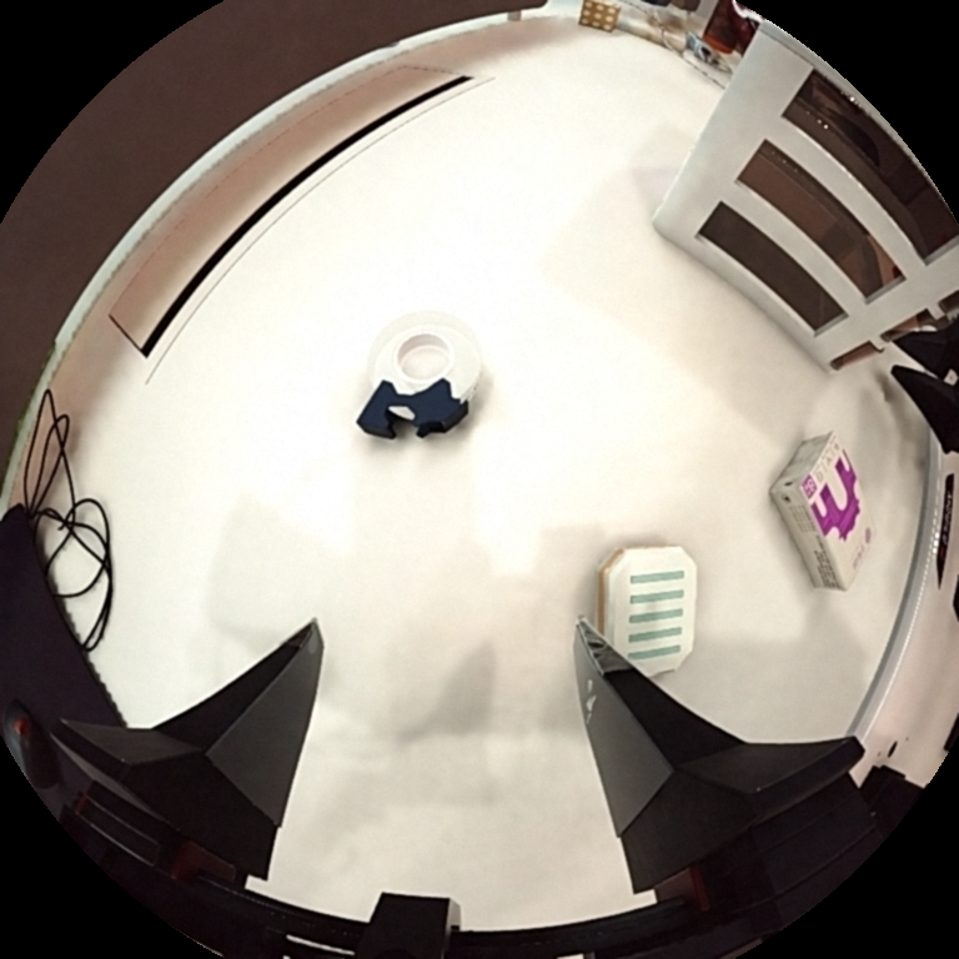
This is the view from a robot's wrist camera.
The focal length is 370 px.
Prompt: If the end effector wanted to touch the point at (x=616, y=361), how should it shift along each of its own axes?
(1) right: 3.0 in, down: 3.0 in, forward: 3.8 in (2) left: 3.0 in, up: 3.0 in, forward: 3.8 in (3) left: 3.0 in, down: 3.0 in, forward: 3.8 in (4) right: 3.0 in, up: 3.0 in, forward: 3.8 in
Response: 4

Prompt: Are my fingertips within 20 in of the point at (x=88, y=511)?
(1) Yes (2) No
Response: 1

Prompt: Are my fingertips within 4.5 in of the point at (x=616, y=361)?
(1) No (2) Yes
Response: 1

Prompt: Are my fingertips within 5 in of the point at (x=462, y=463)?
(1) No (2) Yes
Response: 2

